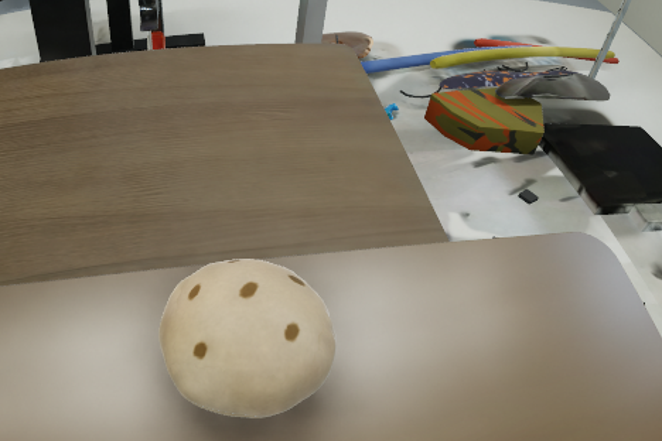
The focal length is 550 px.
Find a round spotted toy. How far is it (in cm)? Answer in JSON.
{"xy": [217, 341], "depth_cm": 13.6}
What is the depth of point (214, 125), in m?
0.443
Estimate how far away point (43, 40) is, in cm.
60.2
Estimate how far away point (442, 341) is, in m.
0.190
